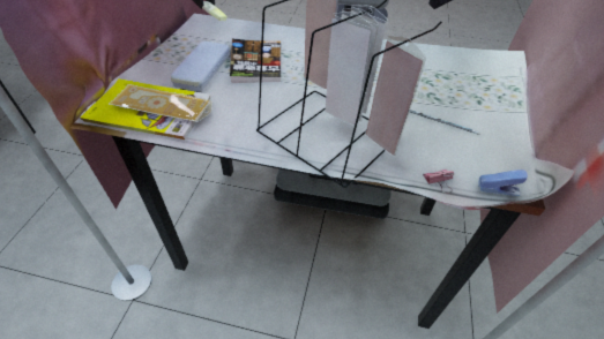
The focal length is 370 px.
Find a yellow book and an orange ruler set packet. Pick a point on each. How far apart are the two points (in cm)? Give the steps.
Yellow book: at (97, 115), depth ~ 85.0 cm
Orange ruler set packet: at (151, 102), depth ~ 87.4 cm
Difference across the image ~ 12.2 cm
Depth difference = 87.4 - 85.0 = 2.4 cm
Total distance = sqrt(difference across the image**2 + depth difference**2) = sqrt(12.2**2 + 2.4**2) = 12.4 cm
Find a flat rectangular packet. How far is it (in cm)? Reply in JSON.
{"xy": [409, 65], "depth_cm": 60.9}
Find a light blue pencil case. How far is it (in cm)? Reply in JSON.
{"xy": [200, 67], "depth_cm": 96.6}
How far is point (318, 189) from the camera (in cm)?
147.7
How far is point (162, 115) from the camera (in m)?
0.858
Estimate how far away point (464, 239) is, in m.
1.541
